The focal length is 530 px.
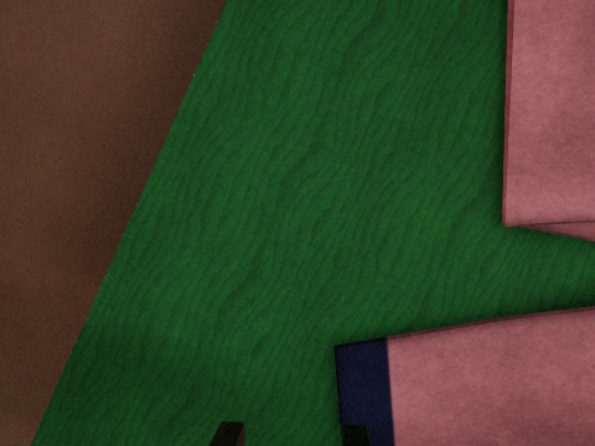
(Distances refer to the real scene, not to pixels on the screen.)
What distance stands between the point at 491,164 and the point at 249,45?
0.123 metres

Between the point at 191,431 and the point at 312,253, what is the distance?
101mm

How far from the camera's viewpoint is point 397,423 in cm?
24.7

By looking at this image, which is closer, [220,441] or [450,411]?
[220,441]

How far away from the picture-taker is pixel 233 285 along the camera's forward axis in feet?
0.799

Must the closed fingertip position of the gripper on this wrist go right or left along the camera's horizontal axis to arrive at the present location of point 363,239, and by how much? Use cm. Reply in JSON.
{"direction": "right", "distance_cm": 3.2}

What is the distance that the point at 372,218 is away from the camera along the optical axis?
243mm

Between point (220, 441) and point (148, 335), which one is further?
point (148, 335)

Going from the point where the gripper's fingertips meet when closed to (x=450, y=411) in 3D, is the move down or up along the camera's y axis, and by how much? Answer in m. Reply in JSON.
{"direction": "down", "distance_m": 0.022}

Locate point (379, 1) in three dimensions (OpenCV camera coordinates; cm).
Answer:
(3.7, -9.9, 23.5)

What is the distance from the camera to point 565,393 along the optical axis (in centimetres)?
24.5

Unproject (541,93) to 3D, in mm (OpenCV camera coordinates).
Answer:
(109, -58, 232)

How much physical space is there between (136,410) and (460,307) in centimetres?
15.8

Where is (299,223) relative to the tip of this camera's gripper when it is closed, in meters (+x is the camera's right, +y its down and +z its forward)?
(0.002, -0.067, 0.089)

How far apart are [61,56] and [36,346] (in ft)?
0.559

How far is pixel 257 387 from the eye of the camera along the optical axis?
248mm

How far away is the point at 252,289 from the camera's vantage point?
244mm

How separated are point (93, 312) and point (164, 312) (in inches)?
1.23

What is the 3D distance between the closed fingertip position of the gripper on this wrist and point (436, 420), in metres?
0.119

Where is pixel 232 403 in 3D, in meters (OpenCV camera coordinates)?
(-0.030, 0.084, 0.248)

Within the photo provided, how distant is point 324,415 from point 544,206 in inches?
5.56

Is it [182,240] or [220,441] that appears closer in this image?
[220,441]

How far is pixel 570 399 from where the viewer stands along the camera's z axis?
24.5 cm

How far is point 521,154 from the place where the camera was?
235 millimetres

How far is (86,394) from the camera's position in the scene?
246 mm
